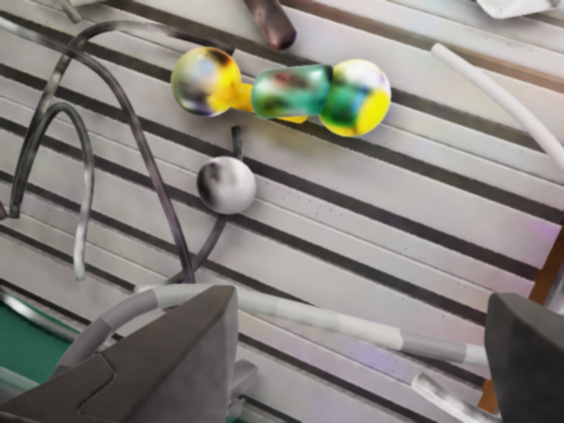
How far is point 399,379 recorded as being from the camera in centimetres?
32.6

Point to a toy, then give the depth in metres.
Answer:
(354,99), 0.302 metres

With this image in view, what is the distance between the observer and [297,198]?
1.118ft

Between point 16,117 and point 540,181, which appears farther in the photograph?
point 16,117

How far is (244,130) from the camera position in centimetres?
34.9

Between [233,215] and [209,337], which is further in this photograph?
[233,215]

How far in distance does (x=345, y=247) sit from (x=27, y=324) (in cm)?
19.1

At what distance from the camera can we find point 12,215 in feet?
1.14

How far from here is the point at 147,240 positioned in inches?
14.62

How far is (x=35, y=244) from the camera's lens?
0.39 m

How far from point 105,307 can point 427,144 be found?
20.0cm

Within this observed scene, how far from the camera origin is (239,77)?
33.3 cm

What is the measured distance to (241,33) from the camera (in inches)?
13.79

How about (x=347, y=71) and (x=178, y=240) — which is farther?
(x=178, y=240)

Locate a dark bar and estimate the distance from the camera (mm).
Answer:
(287,35), 328 mm

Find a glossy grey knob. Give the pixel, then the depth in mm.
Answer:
(217, 176), 320 mm

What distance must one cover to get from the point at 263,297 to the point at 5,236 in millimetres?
287

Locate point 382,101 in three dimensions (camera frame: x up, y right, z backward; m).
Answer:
(0.052, 0.048, -0.307)

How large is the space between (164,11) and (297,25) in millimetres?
78

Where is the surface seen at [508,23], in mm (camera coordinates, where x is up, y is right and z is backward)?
(93, 112, -317)
